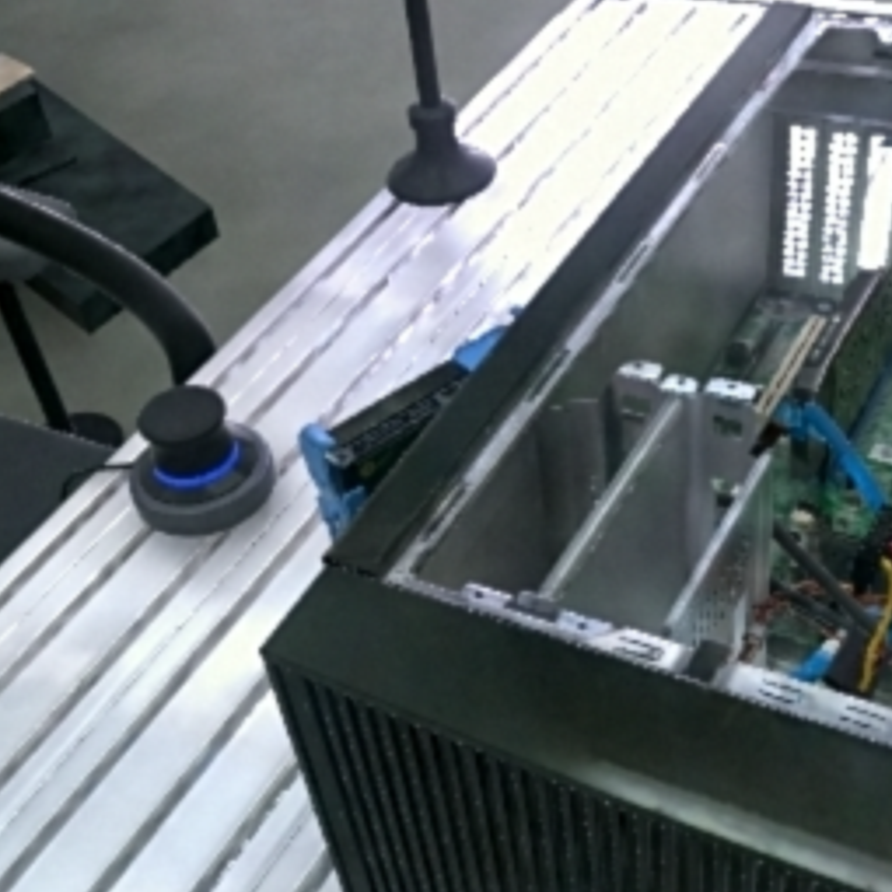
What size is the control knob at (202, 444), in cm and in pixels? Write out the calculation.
True size ≈ 7.8 cm
Edges: (202, 384), (202, 535)
Apparent size = 535 − 384 = 151 px
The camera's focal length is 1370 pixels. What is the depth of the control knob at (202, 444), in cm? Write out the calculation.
Depth = focal length × true size / apparent size = 1370 × 7.8 / 151 = 70.8 cm
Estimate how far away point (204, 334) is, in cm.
101.8
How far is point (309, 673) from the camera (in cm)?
40.7
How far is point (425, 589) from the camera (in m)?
0.428
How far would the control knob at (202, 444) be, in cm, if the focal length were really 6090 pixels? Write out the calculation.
Depth = focal length × true size / apparent size = 6090 × 7.8 / 151 = 314.6 cm
